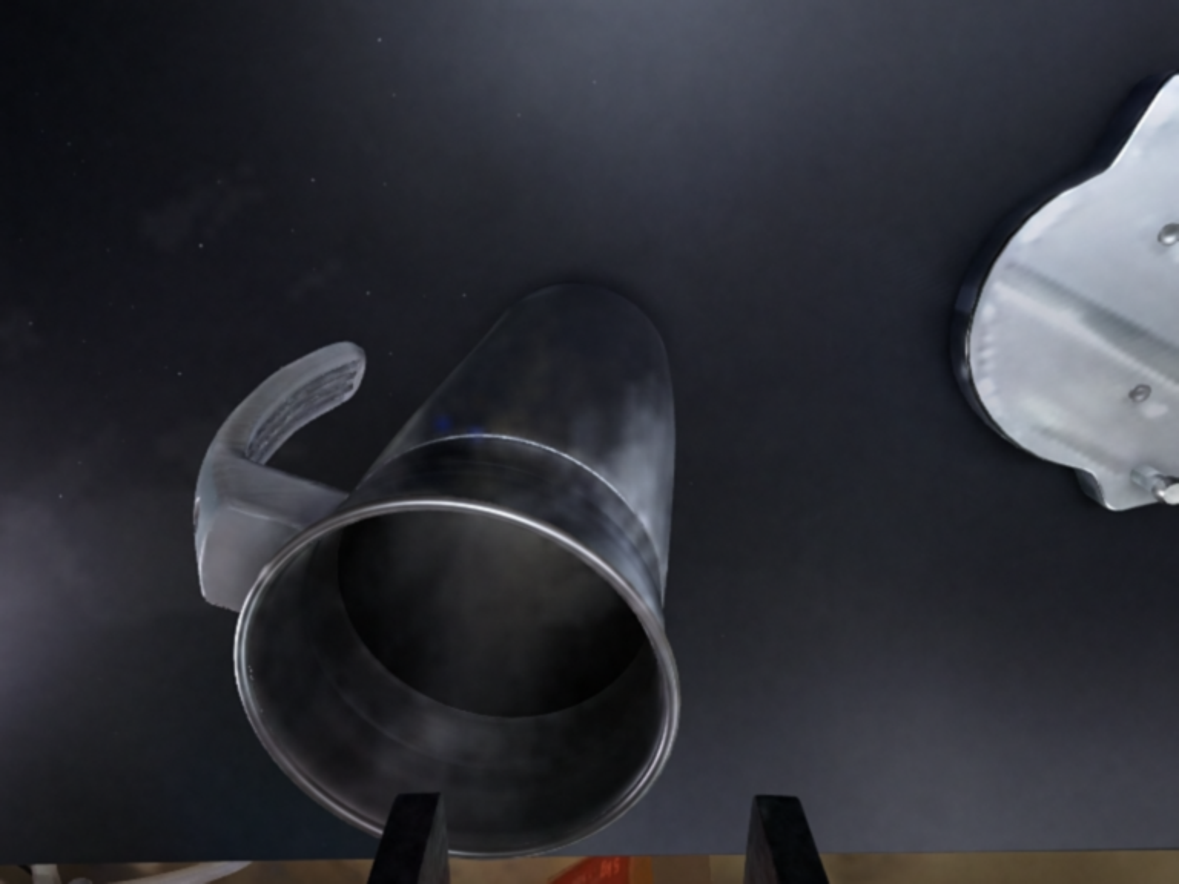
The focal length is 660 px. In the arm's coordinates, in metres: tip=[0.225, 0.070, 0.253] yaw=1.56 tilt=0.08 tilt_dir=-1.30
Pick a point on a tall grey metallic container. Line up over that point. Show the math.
Tall grey metallic container: pixel (453, 570)
Going straight down, the gripper lands at: (630, 396)
Offset right in the picture ≈ -0.056 m
Offset up in the picture ≈ -0.023 m
Picture right, in the arm's axes = (cos(yaw), sin(yaw)) = (cos(1.56), sin(1.56)) = (0.011, 1.000)
Picture up, in the arm's axes = (-sin(yaw), cos(yaw)) = (-1.000, 0.011)
Move = offset right · picture right + offset up · picture up = -0.056 · (0.011, 1.000) + (-0.023) · (-1.000, 0.011) = (0.022, -0.056) m
New position = tip + move = (0.225, 0.070) + (0.022, -0.056) = (0.247, 0.014) m
Length of the move = √(0.022² + (-0.056)²) = 0.060 m
Lined up before moving (within 0.02 m)? 0.060 ≥ 0.02, so no
